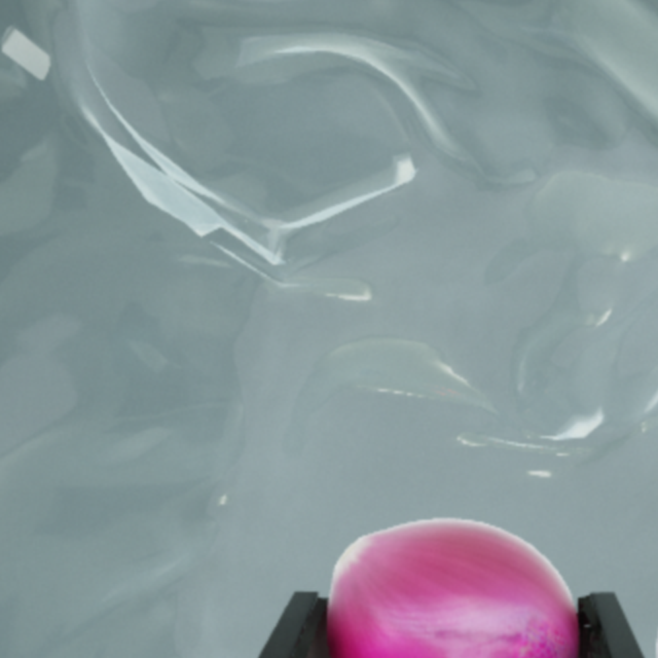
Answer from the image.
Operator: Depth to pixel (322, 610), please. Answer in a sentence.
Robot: Relative to the camera, pixel (322, 610) sits at a depth of 164 mm.
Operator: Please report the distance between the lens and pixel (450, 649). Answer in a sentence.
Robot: In this image, the depth of pixel (450, 649) is roughly 137 mm.
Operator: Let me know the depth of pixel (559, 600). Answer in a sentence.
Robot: Looking through the camera, pixel (559, 600) is about 149 mm away.
